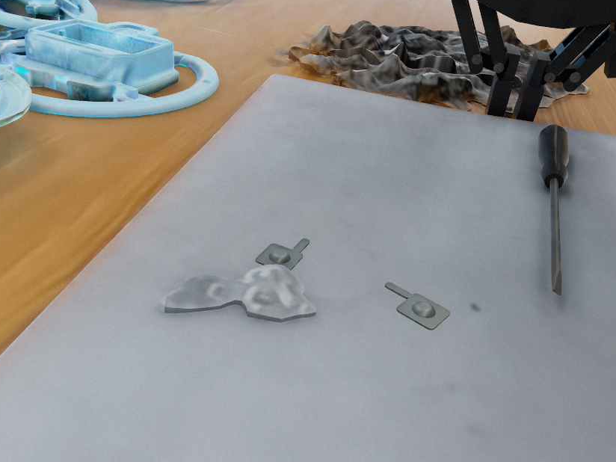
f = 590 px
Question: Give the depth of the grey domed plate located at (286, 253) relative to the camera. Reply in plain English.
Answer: Around 14.9 centimetres.

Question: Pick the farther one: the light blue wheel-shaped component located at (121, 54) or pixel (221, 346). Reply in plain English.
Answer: Looks like the light blue wheel-shaped component located at (121, 54).

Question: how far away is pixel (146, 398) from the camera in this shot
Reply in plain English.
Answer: The depth is 10.7 centimetres.

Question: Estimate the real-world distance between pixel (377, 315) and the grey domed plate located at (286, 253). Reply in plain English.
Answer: ~2.9 centimetres

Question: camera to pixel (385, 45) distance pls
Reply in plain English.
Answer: Somewhere near 35.1 centimetres.

